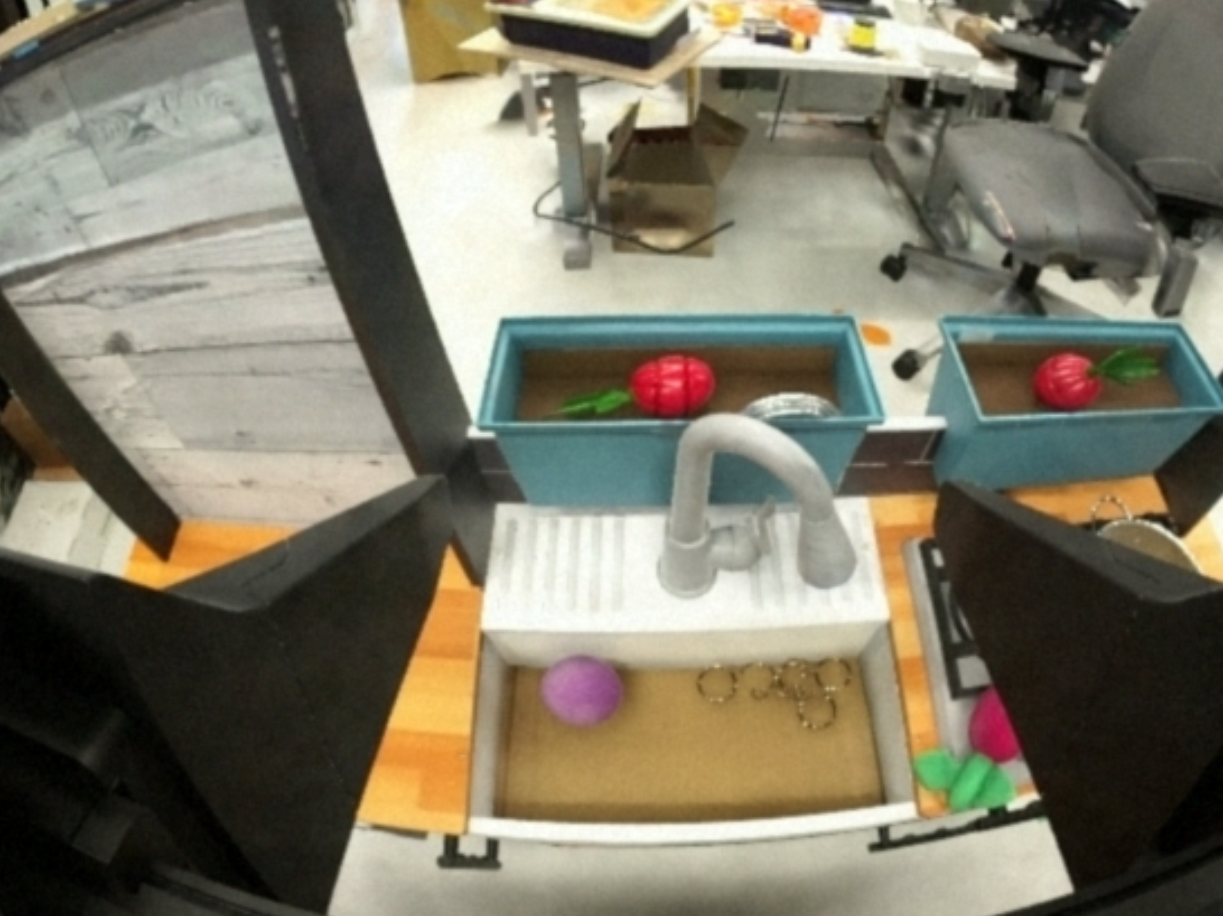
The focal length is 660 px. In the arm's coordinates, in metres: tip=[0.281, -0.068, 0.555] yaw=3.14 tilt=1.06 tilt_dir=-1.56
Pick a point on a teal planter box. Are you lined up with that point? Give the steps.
Teal planter box: pixel (964, 453)
Where the gripper would land, going straight down: (678, 800)
Gap right in the image ≈ 0.214 m
Gap up in the image ≈ 0.205 m
Image right, in the arm's axes = (cos(yaw), sin(yaw)) = (cos(3.14), sin(3.14)) = (-1.000, 0.002)
Image up, in the arm's axes = (-sin(yaw), cos(yaw)) = (-0.002, -1.000)
Move = gap right × image right + gap up × image up = 0.214 × (-1.000, 0.002) + 0.205 × (-0.002, -1.000) = (-0.214, -0.205) m
Target = tip + move = (0.281, -0.068) + (-0.214, -0.205) = (0.067, -0.273) m
Length of the move = √((-0.214)² + (-0.205)²) = 0.296 m
Lined up (within 0.02 m)? 0.296 ≥ 0.02, so no
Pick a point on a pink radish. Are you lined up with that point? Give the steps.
Pink radish: pixel (939, 769)
Where the gripper would land, going straight down: (678, 800)
Gap right in the image ≈ 0.188 m
Gap up in the image ≈ -0.004 m
Image right, in the arm's axes = (cos(yaw), sin(yaw)) = (cos(3.14), sin(3.14)) = (-1.000, 0.002)
Image up, in the arm's axes = (-sin(yaw), cos(yaw)) = (-0.002, -1.000)
Move = gap right × image right + gap up × image up = 0.188 × (-1.000, 0.002) + (-0.004) × (-0.002, -1.000) = (-0.188, 0.004) m
Target = tip + move = (0.281, -0.068) + (-0.188, 0.004) = (0.093, -0.064) m
Length of the move = √((-0.188)² + 0.004²) = 0.188 m
Lined up (within 0.02 m)? 0.188 ≥ 0.02, so no
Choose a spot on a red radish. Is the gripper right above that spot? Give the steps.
Red radish: pixel (1076, 386)
Where the gripper would land, going straight down: (678, 800)
Gap right in the image ≈ 0.302 m
Gap up in the image ≈ 0.229 m
Image right, in the arm's axes = (cos(yaw), sin(yaw)) = (cos(3.14), sin(3.14)) = (-1.000, 0.002)
Image up, in the arm's axes = (-sin(yaw), cos(yaw)) = (-0.002, -1.000)
Move = gap right × image right + gap up × image up = 0.302 × (-1.000, 0.002) + 0.229 × (-0.002, -1.000) = (-0.302, -0.228) m
Target = tip + move = (0.281, -0.068) + (-0.302, -0.228) = (-0.021, -0.296) m
Length of the move = √((-0.302)² + (-0.228)²) = 0.378 m
Lined up (within 0.02 m)? 0.378 ≥ 0.02, so no
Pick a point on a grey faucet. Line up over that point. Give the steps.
Grey faucet: pixel (679, 572)
Where the gripper would land, going straight down: (678, 800)
Gap right in the image ≈ 0.003 m
Gap up in the image ≈ 0.156 m
Image right, in the arm's axes = (cos(yaw), sin(yaw)) = (cos(3.14), sin(3.14)) = (-1.000, 0.002)
Image up, in the arm's axes = (-sin(yaw), cos(yaw)) = (-0.002, -1.000)
Move = gap right × image right + gap up × image up = 0.003 × (-1.000, 0.002) + 0.156 × (-0.002, -1.000) = (-0.003, -0.156) m
Target = tip + move = (0.281, -0.068) + (-0.003, -0.156) = (0.278, -0.224) m
Length of the move = √((-0.003)² + (-0.156)²) = 0.156 m
Lined up before the move (within 0.02 m)? 0.156 ≥ 0.02, so no
